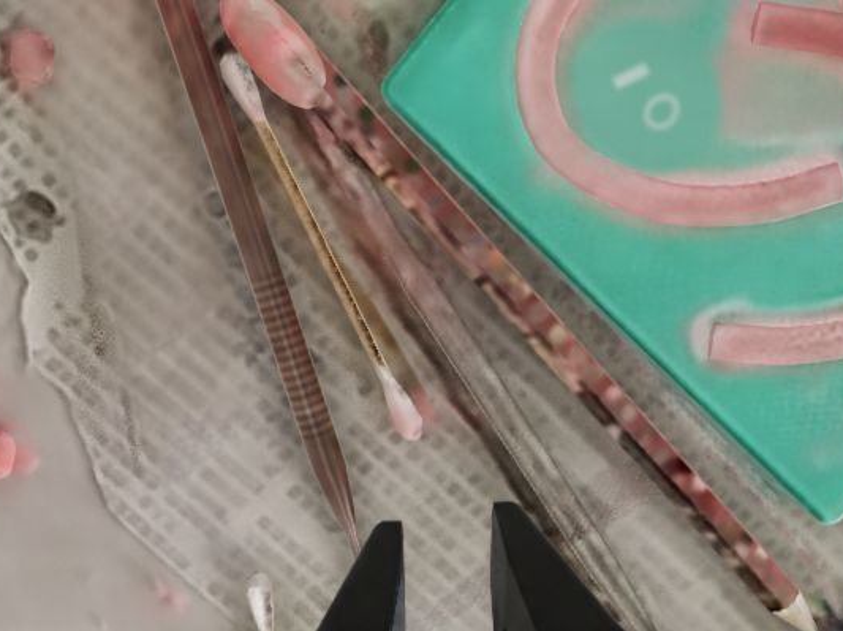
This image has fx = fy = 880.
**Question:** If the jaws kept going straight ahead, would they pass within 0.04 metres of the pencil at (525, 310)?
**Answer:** Yes.

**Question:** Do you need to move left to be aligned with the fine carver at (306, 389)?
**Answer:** Yes.

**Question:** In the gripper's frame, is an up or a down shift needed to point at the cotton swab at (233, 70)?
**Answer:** Up.

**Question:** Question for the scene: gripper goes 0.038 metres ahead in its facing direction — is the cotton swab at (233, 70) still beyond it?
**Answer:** Yes.

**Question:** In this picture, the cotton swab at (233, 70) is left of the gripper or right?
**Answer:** Left.

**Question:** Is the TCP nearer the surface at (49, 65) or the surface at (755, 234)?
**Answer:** The surface at (755, 234).

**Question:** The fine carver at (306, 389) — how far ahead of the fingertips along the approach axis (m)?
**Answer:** 0.047 metres.

